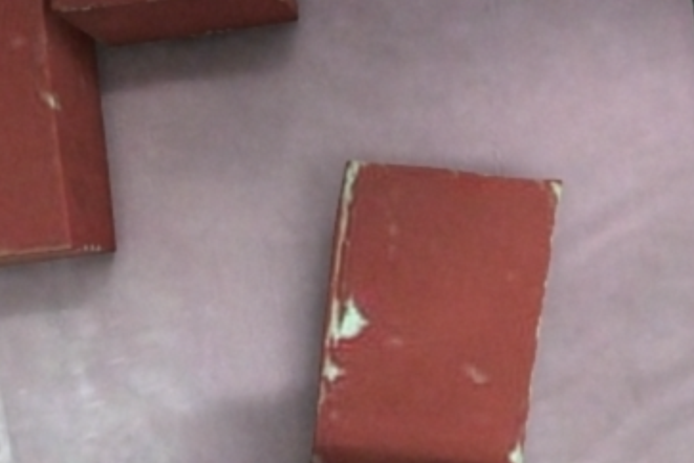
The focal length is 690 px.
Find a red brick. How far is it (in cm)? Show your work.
Location: (433, 396)
Endpoints: (325, 314), (536, 340)
Size in pixels = √((536 - 325)² + (340 - 314)²) = 213 px
Physical size ≈ 11.0 cm
Depth = focal length × physical size / size in pixels = 690 × 11.0 / 213 = 35.6 cm
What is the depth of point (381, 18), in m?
0.409
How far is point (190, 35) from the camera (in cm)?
40.7
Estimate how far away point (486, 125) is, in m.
0.408
